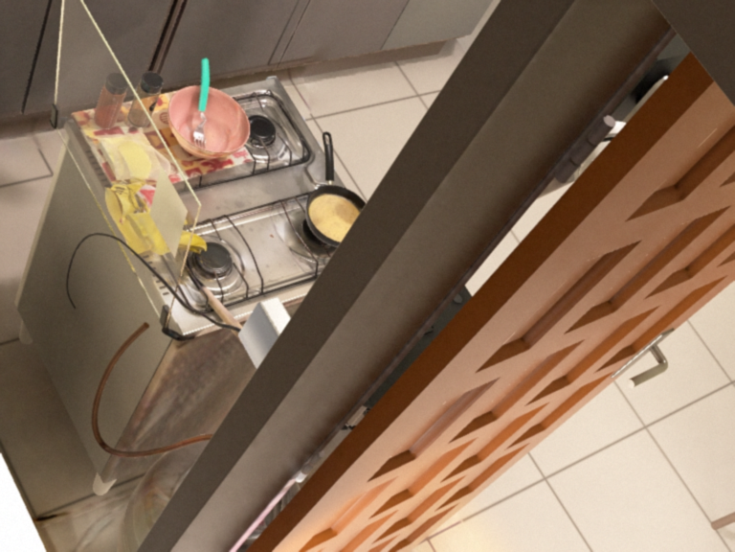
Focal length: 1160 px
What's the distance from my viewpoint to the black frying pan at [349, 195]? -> ~2.29 meters.
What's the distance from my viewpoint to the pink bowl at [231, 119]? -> ~2.25 meters.
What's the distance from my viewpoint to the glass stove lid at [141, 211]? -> ~1.89 meters.
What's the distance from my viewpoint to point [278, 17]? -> ~3.17 meters.
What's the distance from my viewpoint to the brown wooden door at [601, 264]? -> ~1.32 meters.
